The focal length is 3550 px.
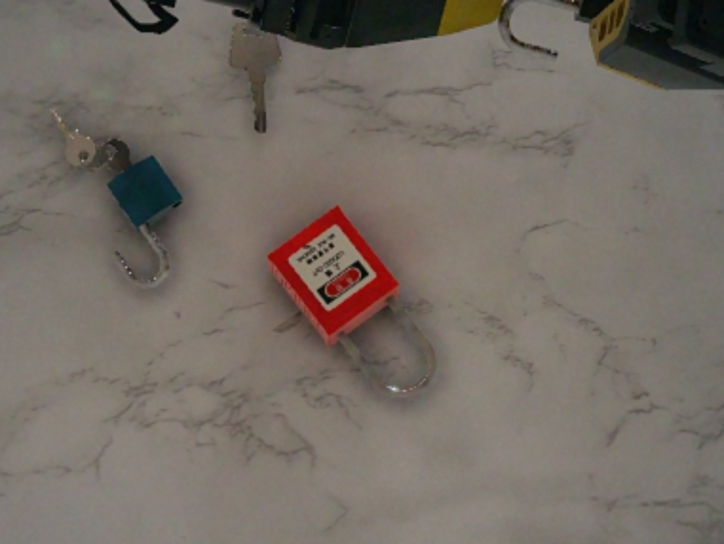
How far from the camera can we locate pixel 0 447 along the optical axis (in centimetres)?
153.3

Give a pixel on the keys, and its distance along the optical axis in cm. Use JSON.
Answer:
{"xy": [76, 149], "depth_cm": 156.6}

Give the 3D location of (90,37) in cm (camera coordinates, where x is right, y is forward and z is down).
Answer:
(-12.1, 158.4, -10.5)

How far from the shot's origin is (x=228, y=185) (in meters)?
1.566

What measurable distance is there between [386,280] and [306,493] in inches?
3.86

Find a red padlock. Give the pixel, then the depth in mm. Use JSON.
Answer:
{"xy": [341, 274], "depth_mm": 1533}

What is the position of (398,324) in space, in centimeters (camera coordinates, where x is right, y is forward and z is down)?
(1.6, 154.9, 2.3)

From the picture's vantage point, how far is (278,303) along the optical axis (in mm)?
1551

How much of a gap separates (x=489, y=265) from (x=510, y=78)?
87 mm

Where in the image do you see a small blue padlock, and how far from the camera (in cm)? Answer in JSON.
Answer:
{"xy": [147, 179], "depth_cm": 155.4}

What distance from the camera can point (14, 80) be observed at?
5.178 ft

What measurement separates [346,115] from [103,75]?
4.32 inches

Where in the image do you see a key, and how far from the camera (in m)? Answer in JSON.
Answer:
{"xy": [255, 58], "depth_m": 1.579}

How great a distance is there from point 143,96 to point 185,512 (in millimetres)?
190

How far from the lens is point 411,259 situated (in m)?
1.557

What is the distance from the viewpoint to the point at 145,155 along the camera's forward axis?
5.148ft

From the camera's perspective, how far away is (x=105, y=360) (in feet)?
5.065

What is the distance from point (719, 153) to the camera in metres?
1.571
